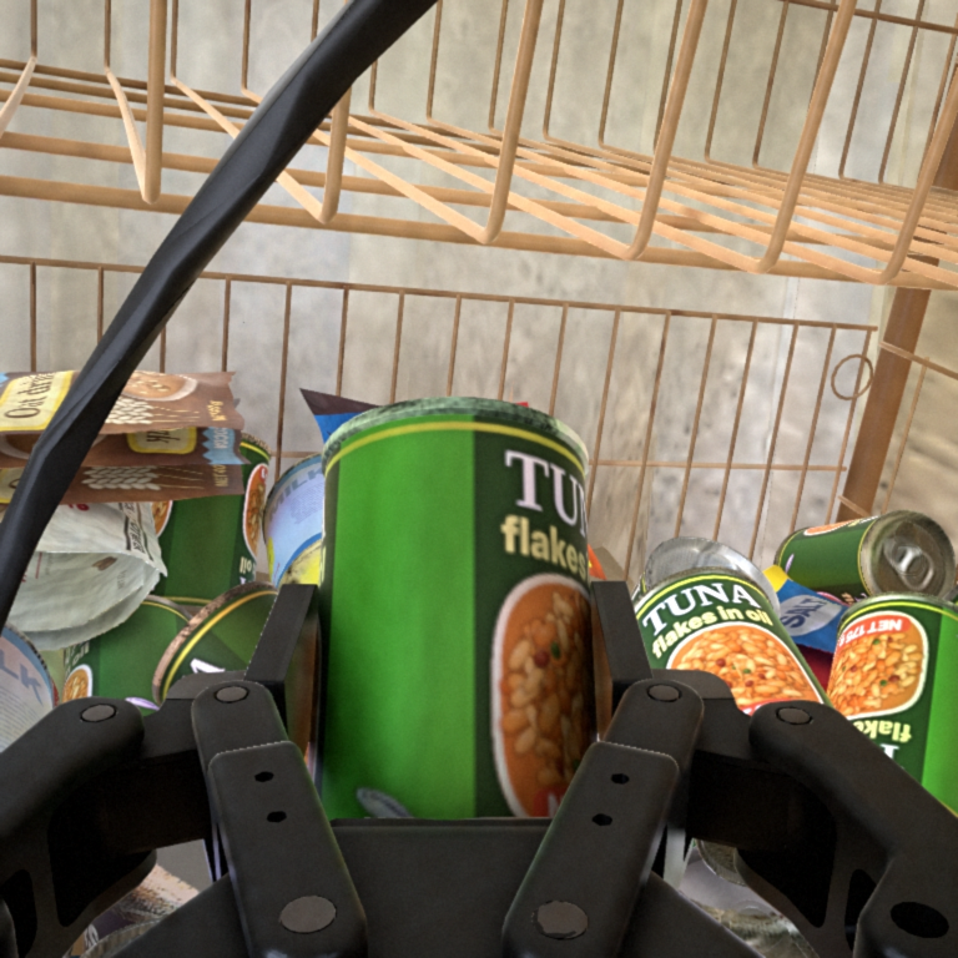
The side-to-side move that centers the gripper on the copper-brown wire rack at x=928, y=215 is 17.8 centimetres right.
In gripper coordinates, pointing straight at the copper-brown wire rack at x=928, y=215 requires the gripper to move up.
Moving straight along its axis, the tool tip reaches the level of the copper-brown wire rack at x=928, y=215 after 24.8 centimetres.
